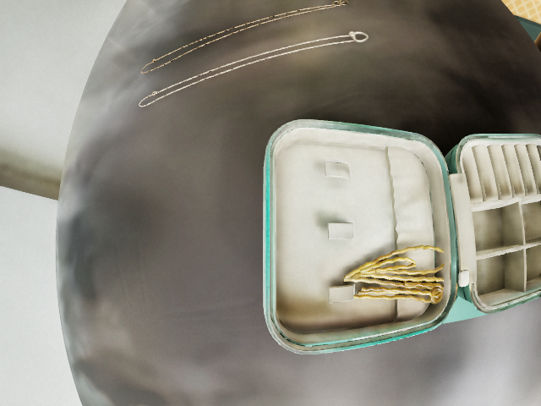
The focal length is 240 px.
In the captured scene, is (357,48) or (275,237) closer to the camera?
(275,237)

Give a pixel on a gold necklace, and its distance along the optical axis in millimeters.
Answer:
(379, 290), 96 millimeters

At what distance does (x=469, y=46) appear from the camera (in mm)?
129

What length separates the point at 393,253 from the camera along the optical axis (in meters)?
0.099

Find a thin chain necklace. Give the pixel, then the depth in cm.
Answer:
(352, 34), 15.7 cm

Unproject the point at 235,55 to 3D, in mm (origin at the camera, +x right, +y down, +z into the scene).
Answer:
(-32, -134, 191)

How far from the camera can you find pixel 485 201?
0.093 m

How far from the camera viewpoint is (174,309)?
163 millimetres

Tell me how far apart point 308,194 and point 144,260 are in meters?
0.150

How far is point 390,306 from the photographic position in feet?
0.327

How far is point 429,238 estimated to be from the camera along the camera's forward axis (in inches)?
4.15

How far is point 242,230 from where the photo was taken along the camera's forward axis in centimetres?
15.9

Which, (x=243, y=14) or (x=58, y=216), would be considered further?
(x=58, y=216)

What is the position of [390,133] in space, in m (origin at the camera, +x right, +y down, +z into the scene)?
(0.058, -0.034, 0.104)

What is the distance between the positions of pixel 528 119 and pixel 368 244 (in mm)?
183

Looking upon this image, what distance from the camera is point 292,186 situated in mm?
108

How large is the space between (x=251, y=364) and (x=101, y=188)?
0.728 feet

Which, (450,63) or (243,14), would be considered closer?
(450,63)

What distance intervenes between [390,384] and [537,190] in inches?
6.00
